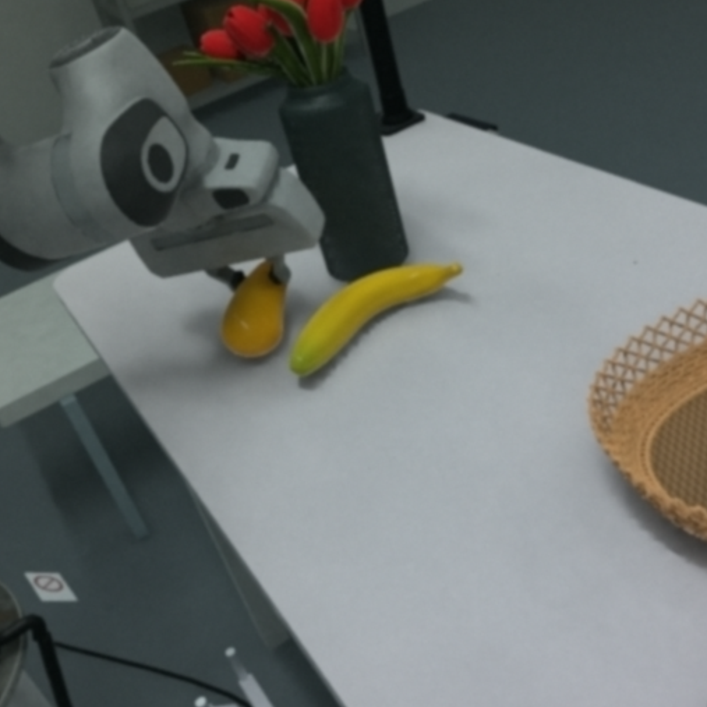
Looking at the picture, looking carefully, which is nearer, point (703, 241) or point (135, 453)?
point (703, 241)

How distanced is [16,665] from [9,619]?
0.050 m

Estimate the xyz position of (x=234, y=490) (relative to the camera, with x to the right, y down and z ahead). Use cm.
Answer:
(-9.8, 11.3, 74.8)

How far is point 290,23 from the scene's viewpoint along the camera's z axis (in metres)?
0.808

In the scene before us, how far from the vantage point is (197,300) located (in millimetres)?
1031

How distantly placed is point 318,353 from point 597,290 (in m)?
0.271

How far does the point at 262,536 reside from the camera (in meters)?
0.695

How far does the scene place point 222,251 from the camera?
886mm

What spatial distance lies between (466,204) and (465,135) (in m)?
0.204

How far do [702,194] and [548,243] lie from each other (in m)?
1.684

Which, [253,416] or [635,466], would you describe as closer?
[635,466]

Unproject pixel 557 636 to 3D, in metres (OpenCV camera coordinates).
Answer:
(0.127, 0.176, 0.558)

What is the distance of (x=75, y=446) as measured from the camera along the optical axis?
219.3 centimetres

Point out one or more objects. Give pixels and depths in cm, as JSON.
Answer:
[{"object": "side table", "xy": [42, 359], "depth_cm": 172.8}, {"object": "yellow banana", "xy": [315, 353], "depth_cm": 82.7}, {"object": "red flowers", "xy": [315, 17], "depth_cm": 79.0}, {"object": "woven tan basket", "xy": [703, 480], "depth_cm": 62.5}, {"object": "yellow orange produce", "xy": [260, 301], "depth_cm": 89.3}]

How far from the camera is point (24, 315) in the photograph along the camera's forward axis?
1898 millimetres

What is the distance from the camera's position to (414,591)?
0.614 meters

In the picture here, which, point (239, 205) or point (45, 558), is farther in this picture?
point (45, 558)

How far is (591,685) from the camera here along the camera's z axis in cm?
52.6
